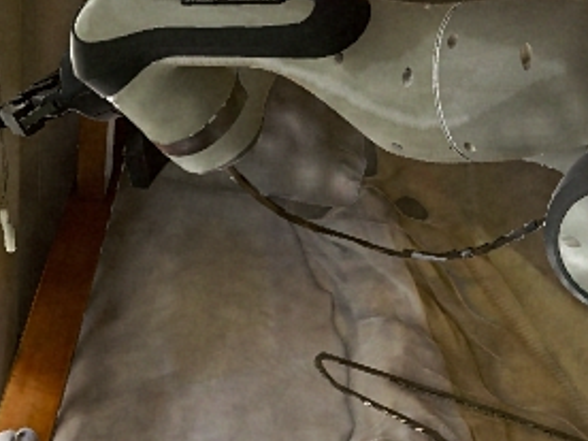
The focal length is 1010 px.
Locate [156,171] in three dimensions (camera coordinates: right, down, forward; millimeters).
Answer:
(-128, -46, 945)

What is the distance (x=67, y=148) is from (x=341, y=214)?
1.835 feet

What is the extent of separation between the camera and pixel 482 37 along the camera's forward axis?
2.065 ft

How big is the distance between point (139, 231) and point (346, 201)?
0.360 metres

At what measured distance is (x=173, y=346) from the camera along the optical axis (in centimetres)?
140.6

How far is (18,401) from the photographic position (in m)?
1.149

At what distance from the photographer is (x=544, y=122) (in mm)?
619

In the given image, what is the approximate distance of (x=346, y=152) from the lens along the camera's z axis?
5.633 ft

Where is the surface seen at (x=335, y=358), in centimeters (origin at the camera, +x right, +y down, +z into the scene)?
(5.4, 17.8, 131.2)

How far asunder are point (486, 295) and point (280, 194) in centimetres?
38.8

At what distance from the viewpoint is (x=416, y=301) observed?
4.960 ft

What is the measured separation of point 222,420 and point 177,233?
0.384m

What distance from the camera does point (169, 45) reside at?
0.722m

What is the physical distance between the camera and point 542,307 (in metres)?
1.635

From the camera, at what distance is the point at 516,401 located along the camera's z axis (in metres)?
1.483

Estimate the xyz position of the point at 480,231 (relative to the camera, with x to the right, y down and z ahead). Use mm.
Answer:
(326, 18, 1769)

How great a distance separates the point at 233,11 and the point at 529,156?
228 millimetres
